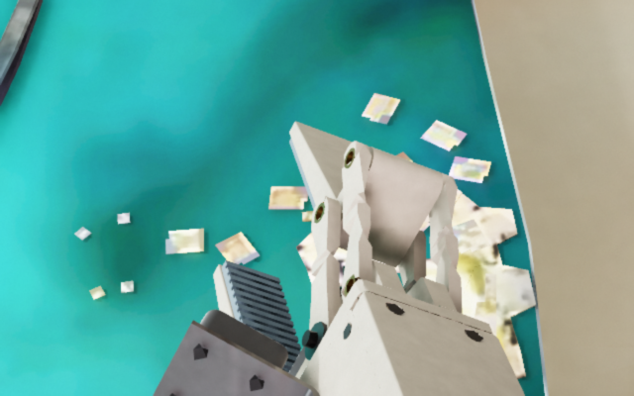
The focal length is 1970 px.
- Is the small notched square at (x=439, y=139) less than 200 centimetres out from the lens?
- Yes
- Say whether point (x=520, y=132) sits closer to the lens than point (x=381, y=225) does.
- No
- What margin of depth does point (x=502, y=5) have over point (x=515, y=331), in centimeters?
- 121.3 centimetres
- Point (x=250, y=270) closer than 79 centimetres to the lens?
- Yes
- Depth to point (x=535, y=368), please. (in centimeters)
- 68.7 centimetres
- What is the depth value of point (x=92, y=266), in centimeters?
- 73.4 centimetres
